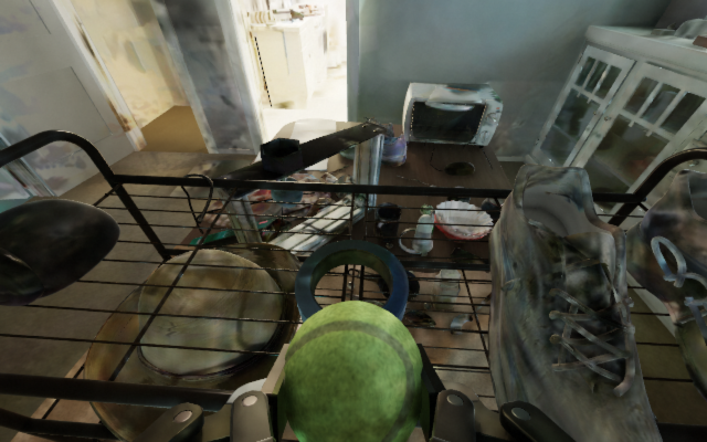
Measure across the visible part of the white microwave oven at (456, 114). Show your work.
Real size ~ 37.5 cm
Opposite edges: (403, 112), (500, 116)
Apparent size = sqrt((500 - 403)**2 + (116 - 112)**2) = 97 px
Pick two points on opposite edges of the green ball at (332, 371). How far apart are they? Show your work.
Real size ~ 5.5 cm
Opposite edges: (285, 371), (420, 371)
Apparent size = 420 - 285 = 135 px
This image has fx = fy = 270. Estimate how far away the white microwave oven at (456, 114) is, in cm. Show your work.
Depth = focal length * real size / apparent size = 270 * 37.5 / 97 = 104.4 cm
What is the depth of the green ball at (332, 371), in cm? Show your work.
Depth = focal length * real size / apparent size = 270 * 5.5 / 135 = 11.0 cm
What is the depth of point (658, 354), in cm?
128.4
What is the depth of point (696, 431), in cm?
18.5
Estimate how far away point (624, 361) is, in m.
0.167
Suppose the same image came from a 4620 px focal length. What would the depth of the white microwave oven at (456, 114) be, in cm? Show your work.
Depth = focal length * real size / apparent size = 4620 * 37.5 / 97 = 1786.1 cm
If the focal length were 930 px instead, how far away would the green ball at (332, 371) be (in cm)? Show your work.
Depth = focal length * real size / apparent size = 930 * 5.5 / 135 = 37.9 cm
